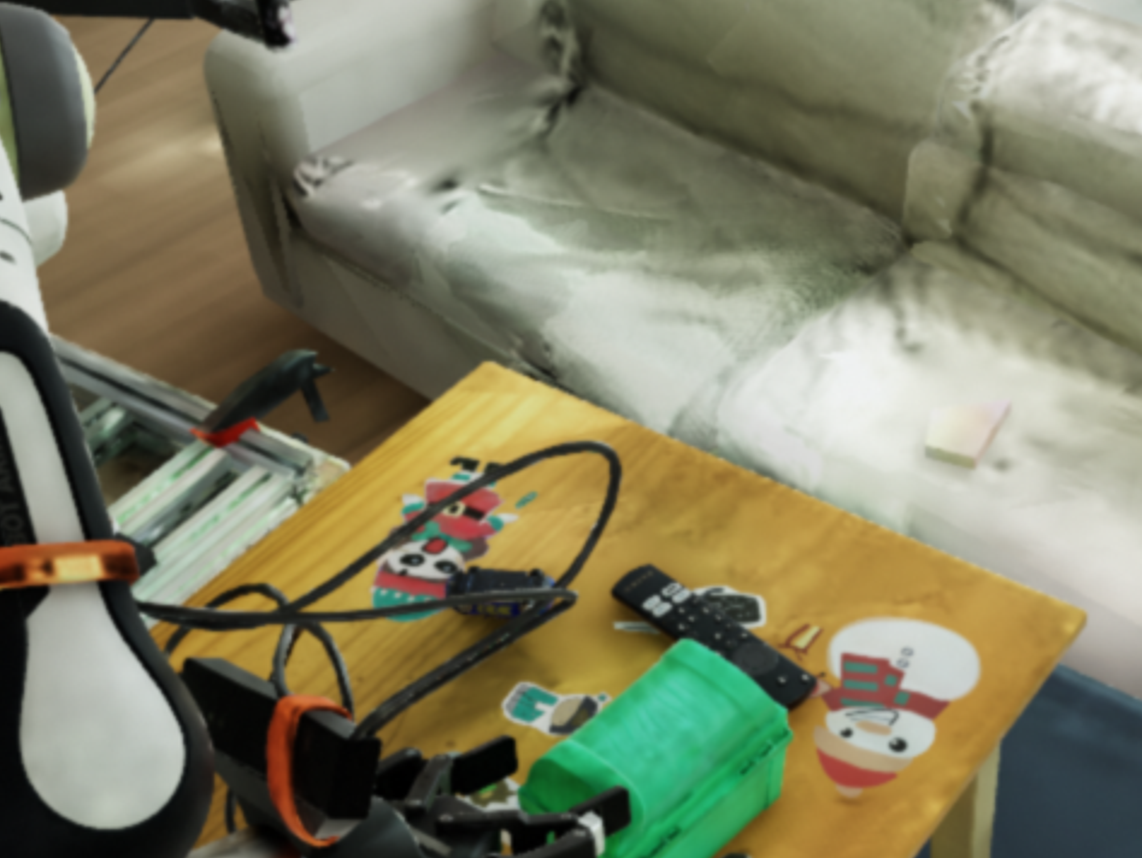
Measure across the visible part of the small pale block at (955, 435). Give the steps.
True span ≈ 8.2 cm
Edge pixels: (925, 435), (996, 435)
Span in the image = 996 − 925 = 71 px
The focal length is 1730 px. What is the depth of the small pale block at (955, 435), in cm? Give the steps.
Distance = focal length × true span / span in the image = 1730 × 8.2 / 71 = 199.8 cm
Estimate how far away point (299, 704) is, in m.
0.747
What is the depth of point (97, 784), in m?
0.636
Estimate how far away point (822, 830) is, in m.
0.978
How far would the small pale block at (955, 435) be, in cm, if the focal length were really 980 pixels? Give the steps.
Distance = focal length × true span / span in the image = 980 × 8.2 / 71 = 113.2 cm
